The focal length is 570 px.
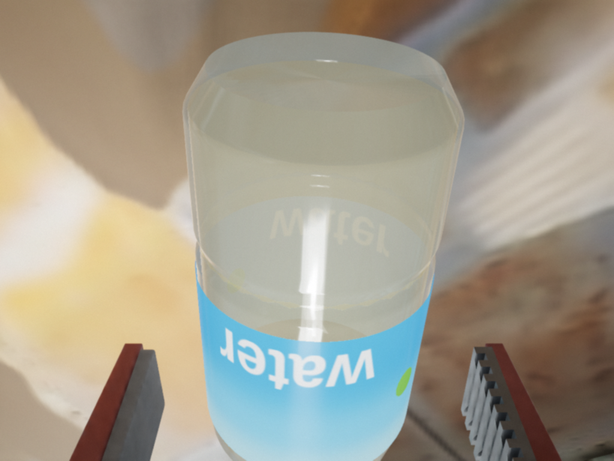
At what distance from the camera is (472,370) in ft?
0.42

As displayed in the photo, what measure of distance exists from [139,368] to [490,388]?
7.3cm

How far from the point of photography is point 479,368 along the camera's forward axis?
0.398 feet

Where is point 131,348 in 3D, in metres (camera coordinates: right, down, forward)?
(-0.039, 0.026, 0.125)

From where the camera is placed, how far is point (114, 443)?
0.345ft

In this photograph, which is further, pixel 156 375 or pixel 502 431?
pixel 156 375

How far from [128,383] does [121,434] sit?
0.01 metres

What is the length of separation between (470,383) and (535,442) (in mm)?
25

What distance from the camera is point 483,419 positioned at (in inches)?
4.67

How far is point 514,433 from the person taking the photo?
10.6 centimetres

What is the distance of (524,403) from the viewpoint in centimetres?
11.3

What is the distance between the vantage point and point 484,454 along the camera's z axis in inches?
4.64

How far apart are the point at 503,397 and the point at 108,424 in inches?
3.01

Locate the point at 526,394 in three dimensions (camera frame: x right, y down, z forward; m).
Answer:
(0.044, 0.033, 0.114)

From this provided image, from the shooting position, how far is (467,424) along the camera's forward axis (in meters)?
0.13

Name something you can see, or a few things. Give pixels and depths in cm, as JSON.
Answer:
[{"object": "clear plastic bottle", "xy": [324, 245], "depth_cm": 10.5}]
